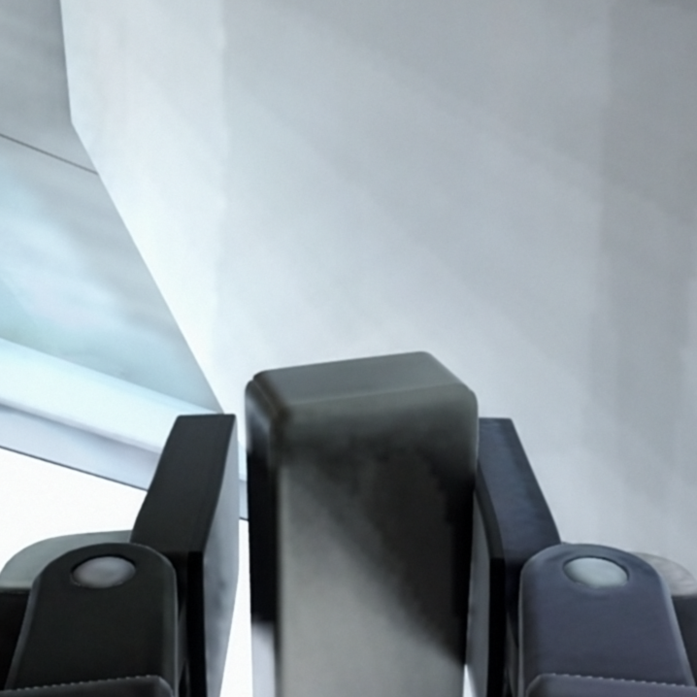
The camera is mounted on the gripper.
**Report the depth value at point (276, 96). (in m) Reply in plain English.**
0.35 m.

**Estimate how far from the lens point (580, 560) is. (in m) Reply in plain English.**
Close to 0.10 m.

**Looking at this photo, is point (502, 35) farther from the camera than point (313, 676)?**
yes

